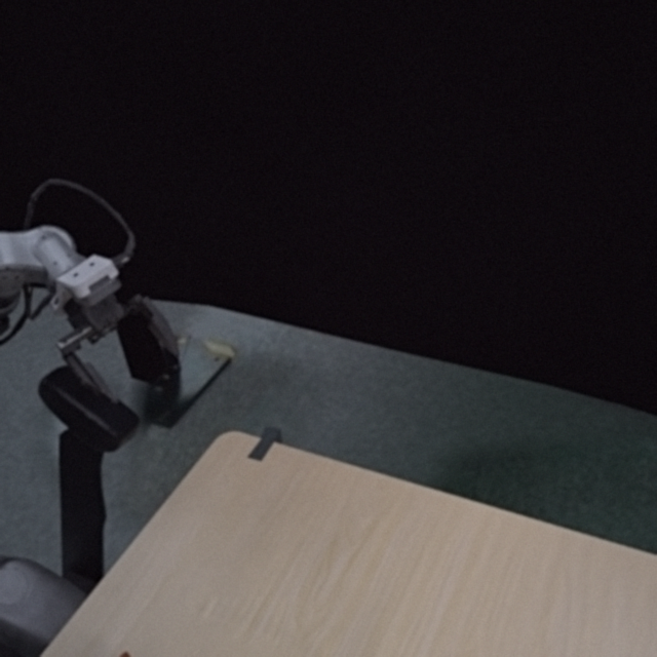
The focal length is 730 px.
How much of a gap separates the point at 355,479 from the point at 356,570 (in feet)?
0.441

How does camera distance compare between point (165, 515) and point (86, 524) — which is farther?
point (86, 524)

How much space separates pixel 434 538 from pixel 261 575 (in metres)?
0.204

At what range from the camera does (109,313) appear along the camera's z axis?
803 mm

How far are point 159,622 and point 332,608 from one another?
188 mm

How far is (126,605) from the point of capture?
2.678 feet

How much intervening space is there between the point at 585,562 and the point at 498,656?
0.510 ft

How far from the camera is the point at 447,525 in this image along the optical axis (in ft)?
2.846

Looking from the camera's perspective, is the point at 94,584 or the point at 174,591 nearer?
the point at 174,591

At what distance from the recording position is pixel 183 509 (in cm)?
92.0

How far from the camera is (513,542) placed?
2.756 feet

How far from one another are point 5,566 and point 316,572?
1.288 ft

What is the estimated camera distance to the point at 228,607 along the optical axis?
0.804 m

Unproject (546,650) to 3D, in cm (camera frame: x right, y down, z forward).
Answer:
(21.9, 32.2, 73.4)

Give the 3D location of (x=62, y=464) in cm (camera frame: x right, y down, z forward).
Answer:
(-36.4, 18.6, 100.1)

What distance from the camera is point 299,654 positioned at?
2.469 feet

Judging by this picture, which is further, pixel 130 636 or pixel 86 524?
pixel 86 524

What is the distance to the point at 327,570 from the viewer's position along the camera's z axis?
2.726 ft

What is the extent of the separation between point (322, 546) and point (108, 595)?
9.78 inches

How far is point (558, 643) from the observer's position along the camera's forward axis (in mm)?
739

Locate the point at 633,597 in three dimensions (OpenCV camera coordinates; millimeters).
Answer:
(322, 284, 772)

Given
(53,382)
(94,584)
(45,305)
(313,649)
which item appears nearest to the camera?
(313,649)

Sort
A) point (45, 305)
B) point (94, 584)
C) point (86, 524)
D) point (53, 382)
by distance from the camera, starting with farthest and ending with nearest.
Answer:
point (94, 584) → point (86, 524) → point (53, 382) → point (45, 305)
